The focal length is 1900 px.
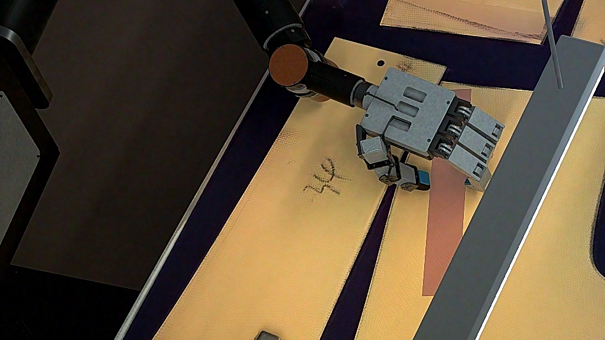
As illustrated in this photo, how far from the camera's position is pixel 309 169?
9.640 feet

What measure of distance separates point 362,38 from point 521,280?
528mm

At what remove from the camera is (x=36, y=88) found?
9.008 ft

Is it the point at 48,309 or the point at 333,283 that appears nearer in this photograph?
the point at 333,283

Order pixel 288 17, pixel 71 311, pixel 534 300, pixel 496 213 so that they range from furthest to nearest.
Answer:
pixel 71 311, pixel 288 17, pixel 534 300, pixel 496 213

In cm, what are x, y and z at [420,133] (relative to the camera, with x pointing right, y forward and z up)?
(17.1, 274.4, 5.3)

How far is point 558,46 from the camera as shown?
1.552 meters

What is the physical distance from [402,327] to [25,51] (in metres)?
0.669

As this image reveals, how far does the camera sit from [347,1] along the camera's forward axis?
3.106 meters

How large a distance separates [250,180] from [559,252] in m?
0.503

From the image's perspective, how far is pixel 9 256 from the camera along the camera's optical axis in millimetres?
2746

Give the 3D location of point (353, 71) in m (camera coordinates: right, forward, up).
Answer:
(0.081, 3.022, 0.157)

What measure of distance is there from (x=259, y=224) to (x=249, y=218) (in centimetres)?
2.0

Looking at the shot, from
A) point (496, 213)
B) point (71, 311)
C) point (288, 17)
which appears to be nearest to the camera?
point (496, 213)

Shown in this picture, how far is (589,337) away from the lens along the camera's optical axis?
2681 millimetres

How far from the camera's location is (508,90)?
9.639 ft

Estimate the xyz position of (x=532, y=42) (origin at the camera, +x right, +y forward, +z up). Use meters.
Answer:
(0.359, 2.973, 0.200)

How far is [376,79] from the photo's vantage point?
3.003 meters

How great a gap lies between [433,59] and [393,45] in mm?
73

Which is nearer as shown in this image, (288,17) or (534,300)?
(534,300)

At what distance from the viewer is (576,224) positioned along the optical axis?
2.785 m

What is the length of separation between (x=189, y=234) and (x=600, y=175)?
63.2 cm
